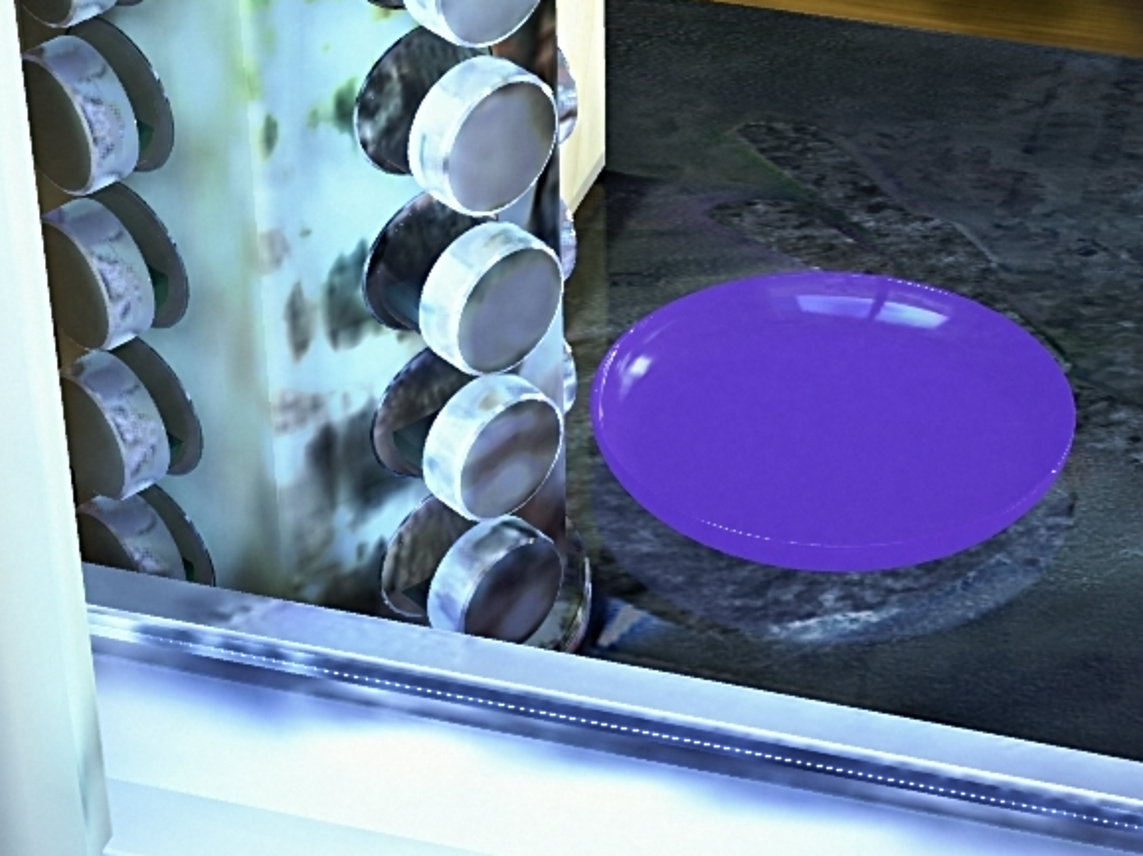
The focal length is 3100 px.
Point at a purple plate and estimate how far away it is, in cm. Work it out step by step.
Pixel: (954, 428)
Endpoints: (591, 421), (1075, 421)
Span in pixels = 1075 - 591 = 484 px
Actual span ≈ 18.7 cm
Depth = focal length × actual span / span in pixels = 3100 × 18.7 / 484 = 119.8 cm
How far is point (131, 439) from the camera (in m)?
0.973
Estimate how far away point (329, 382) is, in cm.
96.5
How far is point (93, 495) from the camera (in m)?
1.062
